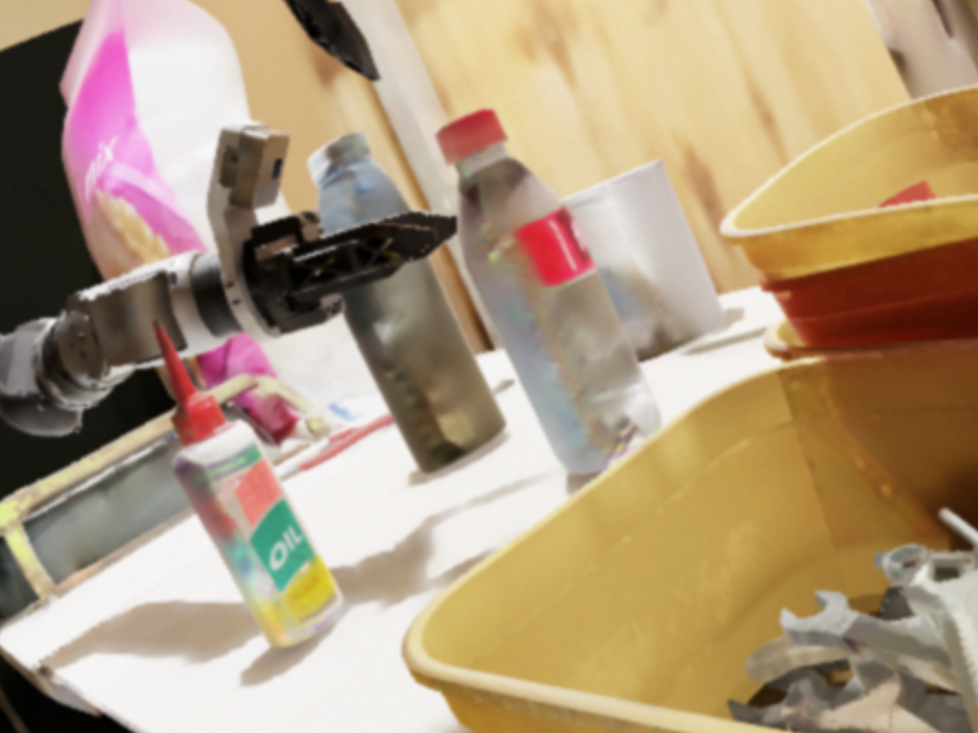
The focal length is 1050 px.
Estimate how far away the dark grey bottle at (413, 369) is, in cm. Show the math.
Physical size ≈ 6.9 cm
Edges: (377, 387), (468, 344)
Apparent size = √((468 - 377)² + (387 - 344)²) = 101 px
Depth = focal length · physical size / apparent size = 1050 · 6.9 / 101 = 71.7 cm
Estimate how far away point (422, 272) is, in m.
0.70
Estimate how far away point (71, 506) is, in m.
1.01
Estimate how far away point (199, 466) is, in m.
0.47
